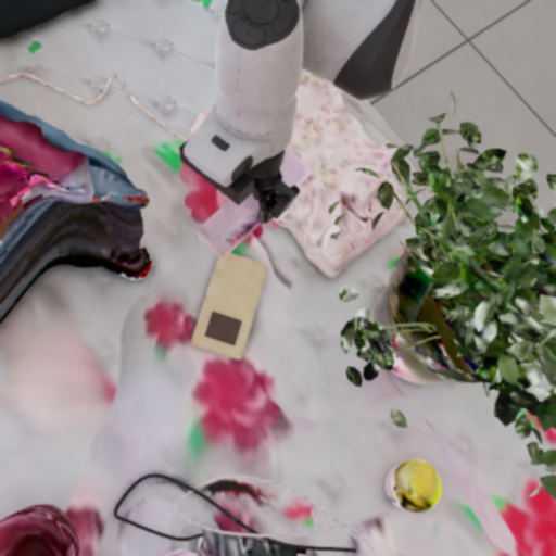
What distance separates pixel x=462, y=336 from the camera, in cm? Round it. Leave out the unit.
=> 77
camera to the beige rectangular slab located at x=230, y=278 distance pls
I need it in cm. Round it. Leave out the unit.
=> 102
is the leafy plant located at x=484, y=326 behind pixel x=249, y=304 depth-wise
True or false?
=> false
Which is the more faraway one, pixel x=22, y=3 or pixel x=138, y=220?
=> pixel x=22, y=3
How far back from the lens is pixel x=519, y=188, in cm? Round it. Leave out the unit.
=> 81
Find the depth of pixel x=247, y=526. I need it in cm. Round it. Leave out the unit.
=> 88
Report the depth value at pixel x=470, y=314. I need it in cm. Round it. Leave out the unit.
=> 76
